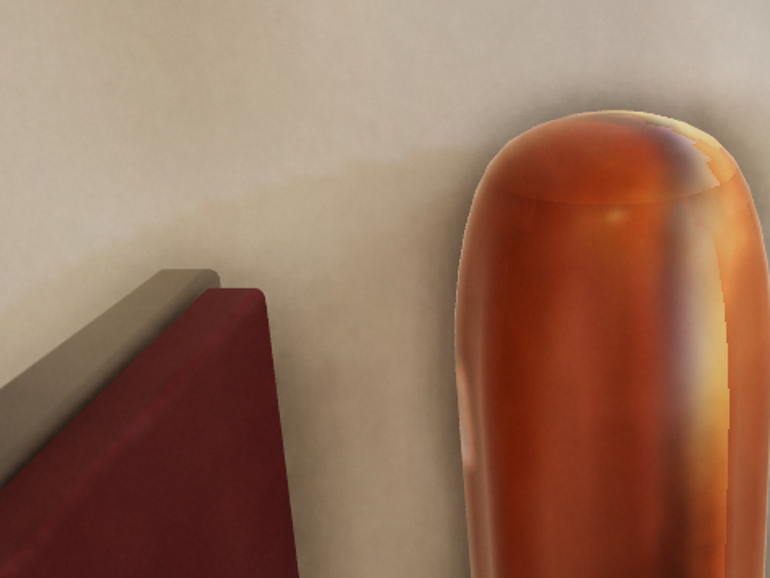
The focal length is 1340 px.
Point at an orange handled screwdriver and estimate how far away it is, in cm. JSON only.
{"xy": [570, 389], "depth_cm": 7.4}
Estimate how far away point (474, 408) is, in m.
0.08
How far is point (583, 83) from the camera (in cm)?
8.6
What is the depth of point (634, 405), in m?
0.07
